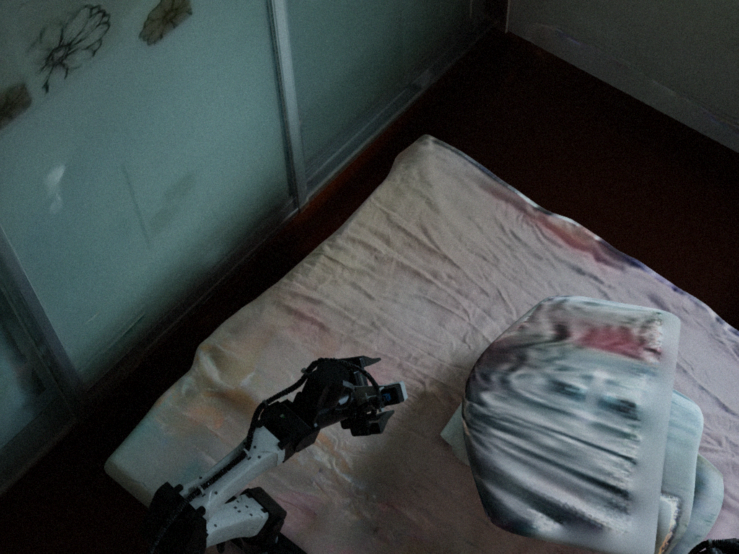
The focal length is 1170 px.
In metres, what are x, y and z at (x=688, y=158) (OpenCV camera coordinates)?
(0.862, -0.320, 3.156)

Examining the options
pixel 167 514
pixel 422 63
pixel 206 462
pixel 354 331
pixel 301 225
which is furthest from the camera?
pixel 422 63

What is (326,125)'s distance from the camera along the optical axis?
3047 mm

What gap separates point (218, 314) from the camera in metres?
2.94

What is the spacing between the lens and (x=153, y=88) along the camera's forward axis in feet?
7.53

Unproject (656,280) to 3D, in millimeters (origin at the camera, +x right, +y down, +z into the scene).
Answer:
(608, 7, 2480)

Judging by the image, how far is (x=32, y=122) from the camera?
2.07 m

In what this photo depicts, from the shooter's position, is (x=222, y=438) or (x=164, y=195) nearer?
(x=222, y=438)

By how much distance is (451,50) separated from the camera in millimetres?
3372

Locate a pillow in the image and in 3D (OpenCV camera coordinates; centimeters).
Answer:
[605,389], at (43.8, 20.9, 216.6)

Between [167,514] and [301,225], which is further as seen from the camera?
[301,225]

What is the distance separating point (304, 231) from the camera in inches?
120.69

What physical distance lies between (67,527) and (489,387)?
1086 mm

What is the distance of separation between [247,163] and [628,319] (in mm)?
985

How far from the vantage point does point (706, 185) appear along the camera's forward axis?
310.7cm

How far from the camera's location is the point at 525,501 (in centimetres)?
204.7

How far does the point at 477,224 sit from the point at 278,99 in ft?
1.81

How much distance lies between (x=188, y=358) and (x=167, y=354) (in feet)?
0.18
